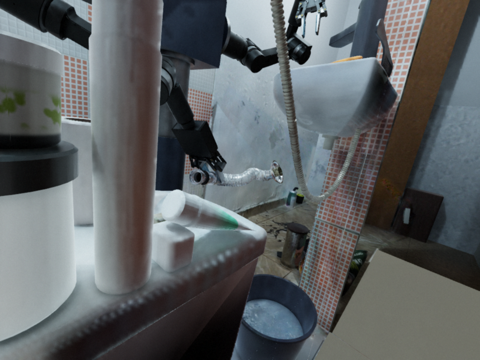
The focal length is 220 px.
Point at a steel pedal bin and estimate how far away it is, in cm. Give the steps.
Pixel: (293, 251)
Endpoints: (285, 266), (300, 224)
Apparent size = sqrt((300 - 285)**2 + (266 - 224)**2) = 45 px
Real size ~ 31.7 cm
Distance = focal length * real size / apparent size = 220 * 31.7 / 45 = 155.0 cm
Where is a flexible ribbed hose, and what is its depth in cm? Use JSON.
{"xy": [290, 111], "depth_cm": 32.8}
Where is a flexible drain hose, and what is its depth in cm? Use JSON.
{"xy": [275, 170], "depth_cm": 85.2}
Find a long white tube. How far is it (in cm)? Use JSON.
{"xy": [131, 60], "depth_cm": 13.5}
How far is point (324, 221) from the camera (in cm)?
107.2
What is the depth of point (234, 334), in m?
0.321
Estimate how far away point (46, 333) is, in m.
0.139
